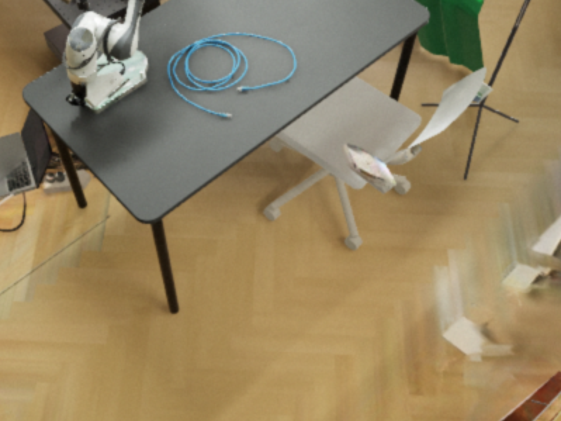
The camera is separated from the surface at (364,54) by 2.4 metres.
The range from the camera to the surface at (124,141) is 2.2 metres.
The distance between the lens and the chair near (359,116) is 2.7 metres.
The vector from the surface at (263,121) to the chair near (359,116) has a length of 0.5 metres.
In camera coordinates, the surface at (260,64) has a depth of 2.4 metres.
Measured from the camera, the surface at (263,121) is 2.2 metres away.
